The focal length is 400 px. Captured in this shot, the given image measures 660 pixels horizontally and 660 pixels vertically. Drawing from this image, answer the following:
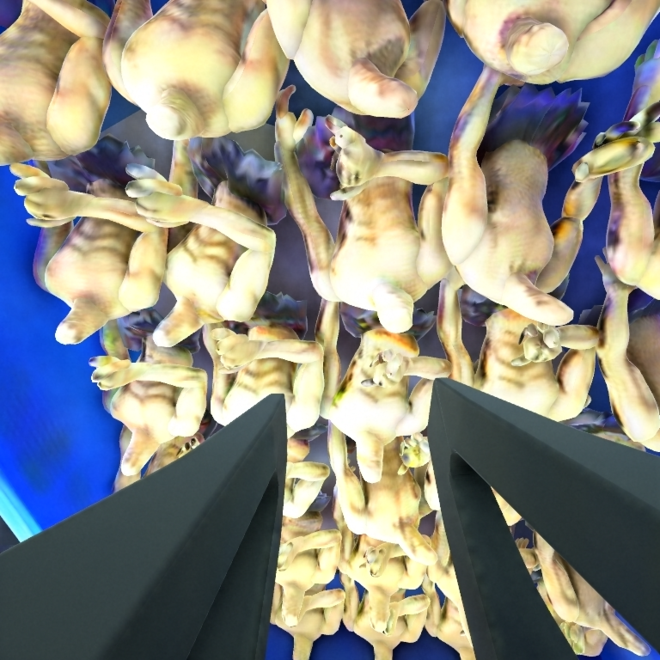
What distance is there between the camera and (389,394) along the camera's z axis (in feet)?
0.800

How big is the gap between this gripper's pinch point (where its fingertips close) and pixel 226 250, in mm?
156

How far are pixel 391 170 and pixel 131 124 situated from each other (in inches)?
6.43

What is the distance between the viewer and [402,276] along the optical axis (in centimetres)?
19.3

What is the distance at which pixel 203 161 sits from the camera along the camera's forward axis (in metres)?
0.203

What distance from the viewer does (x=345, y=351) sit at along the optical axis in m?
0.295

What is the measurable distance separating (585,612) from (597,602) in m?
0.011

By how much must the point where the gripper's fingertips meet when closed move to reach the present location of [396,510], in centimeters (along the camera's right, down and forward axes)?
(4.0, 10.8, 19.4)

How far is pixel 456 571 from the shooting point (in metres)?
0.064

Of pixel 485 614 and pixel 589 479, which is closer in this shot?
pixel 589 479

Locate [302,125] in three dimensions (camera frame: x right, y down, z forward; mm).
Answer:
(-14, -101, 197)

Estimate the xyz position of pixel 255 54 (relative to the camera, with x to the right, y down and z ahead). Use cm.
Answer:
(-3.0, -11.0, 15.9)

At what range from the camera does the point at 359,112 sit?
166 mm

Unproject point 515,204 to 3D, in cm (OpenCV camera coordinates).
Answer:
(8.1, -5.5, 17.4)

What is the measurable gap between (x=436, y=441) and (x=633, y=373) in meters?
0.190

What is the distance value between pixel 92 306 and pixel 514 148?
0.766 feet

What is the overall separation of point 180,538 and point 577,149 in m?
0.261

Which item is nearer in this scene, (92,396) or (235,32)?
(235,32)

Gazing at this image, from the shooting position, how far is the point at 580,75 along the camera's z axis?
15.2cm

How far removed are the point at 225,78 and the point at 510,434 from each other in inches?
6.95

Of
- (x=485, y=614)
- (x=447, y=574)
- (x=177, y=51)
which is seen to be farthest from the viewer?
(x=447, y=574)

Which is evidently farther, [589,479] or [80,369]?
[80,369]

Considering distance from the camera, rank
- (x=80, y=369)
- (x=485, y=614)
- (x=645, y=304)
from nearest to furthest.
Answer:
(x=485, y=614) → (x=645, y=304) → (x=80, y=369)

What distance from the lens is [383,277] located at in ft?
0.636

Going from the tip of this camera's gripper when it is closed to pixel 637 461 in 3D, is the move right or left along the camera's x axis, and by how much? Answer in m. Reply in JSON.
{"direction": "right", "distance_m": 0.022}

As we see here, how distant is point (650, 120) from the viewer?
14.7cm

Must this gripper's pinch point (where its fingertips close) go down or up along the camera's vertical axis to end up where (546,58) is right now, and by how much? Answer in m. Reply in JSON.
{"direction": "up", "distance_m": 0.103}
